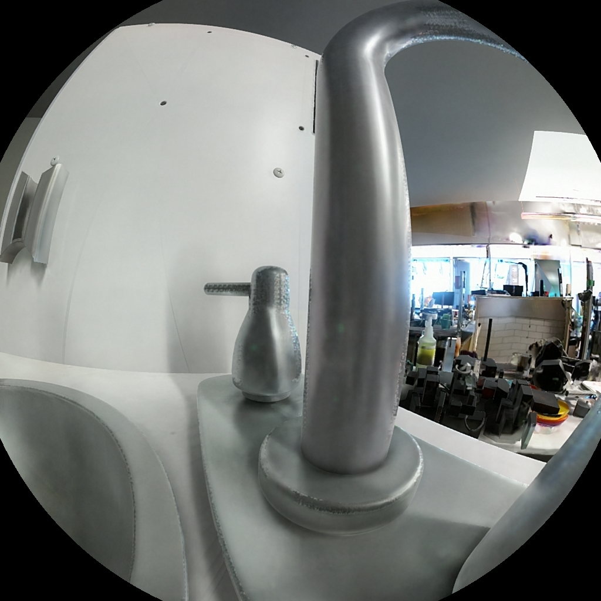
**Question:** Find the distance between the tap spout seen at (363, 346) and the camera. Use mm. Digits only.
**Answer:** 32

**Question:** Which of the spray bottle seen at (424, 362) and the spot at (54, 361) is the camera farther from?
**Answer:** spray bottle seen at (424, 362)

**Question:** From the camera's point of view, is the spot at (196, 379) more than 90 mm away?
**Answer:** Yes.

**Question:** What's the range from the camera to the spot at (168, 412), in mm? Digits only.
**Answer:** 82

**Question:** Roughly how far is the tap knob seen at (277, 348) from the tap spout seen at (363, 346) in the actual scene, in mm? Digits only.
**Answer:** 47

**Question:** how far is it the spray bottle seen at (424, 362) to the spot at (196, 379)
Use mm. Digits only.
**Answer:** 1013

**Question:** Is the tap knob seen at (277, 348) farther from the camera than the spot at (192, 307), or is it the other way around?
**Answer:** spot at (192, 307)

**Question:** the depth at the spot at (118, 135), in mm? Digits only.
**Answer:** 101

